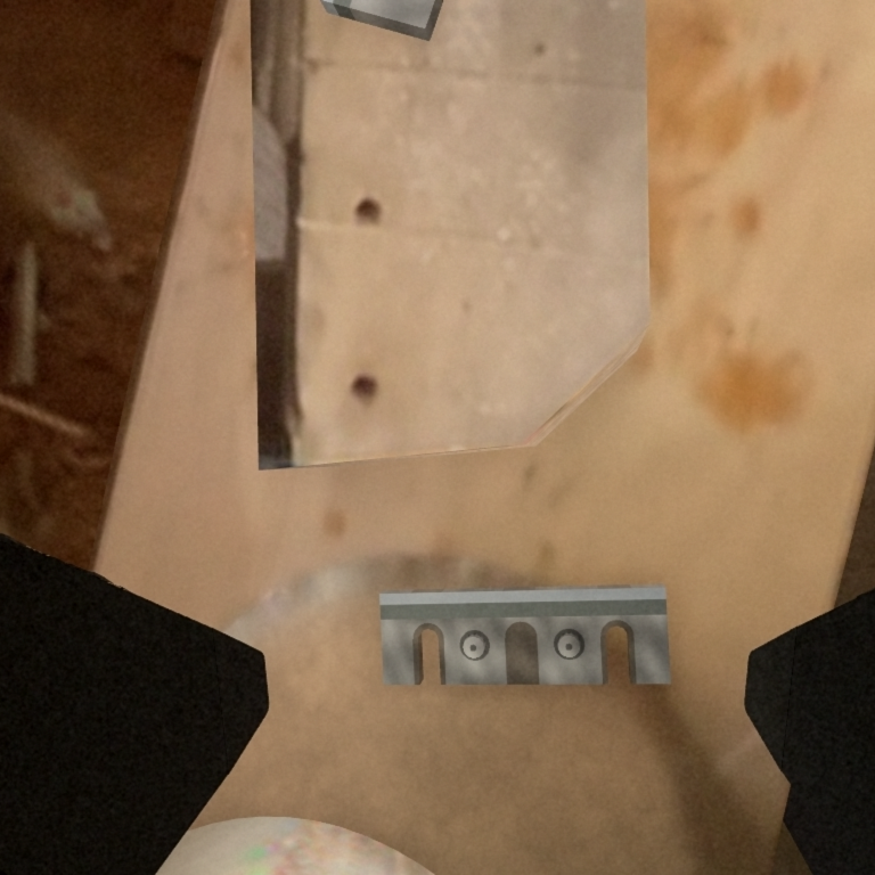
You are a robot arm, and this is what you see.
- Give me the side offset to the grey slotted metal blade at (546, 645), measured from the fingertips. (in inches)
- Estimate: 0.4in right.
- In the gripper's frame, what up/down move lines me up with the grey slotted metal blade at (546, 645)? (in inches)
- It's 1.4in down in the gripper's frame.
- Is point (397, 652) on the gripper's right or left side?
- Hmm, left.
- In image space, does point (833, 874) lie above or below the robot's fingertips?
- Point (833, 874) appears below the robot's fingertips in the photo.
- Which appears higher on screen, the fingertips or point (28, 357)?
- Point (28, 357) is higher in the image.
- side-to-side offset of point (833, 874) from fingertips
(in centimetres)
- Just about 18.8cm right.
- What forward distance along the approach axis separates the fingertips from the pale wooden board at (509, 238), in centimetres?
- Around 4.6cm to go.
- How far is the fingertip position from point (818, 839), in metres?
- The fingertips are 0.383m from point (818, 839).
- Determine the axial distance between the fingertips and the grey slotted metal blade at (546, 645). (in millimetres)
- About 57mm, forward only.
